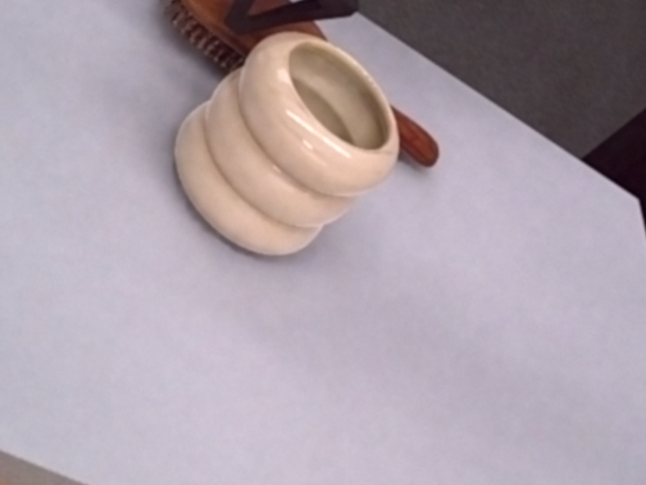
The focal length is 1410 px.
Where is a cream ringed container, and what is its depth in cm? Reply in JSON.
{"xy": [284, 145], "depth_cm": 75.9}
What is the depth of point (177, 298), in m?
0.759
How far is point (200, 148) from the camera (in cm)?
79.7
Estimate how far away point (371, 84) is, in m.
0.825
